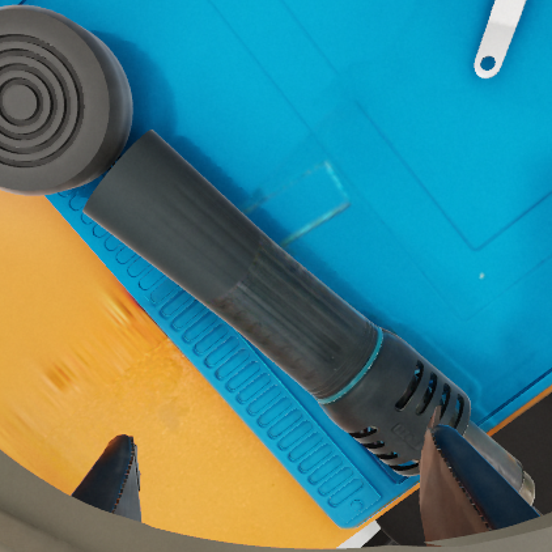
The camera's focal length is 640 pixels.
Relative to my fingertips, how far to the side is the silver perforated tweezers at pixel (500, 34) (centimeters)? 7.8 centimeters to the right
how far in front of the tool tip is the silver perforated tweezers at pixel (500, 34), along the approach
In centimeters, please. 14.7 centimeters
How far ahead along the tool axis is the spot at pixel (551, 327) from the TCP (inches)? 4.4 inches
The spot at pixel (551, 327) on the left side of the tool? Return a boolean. False
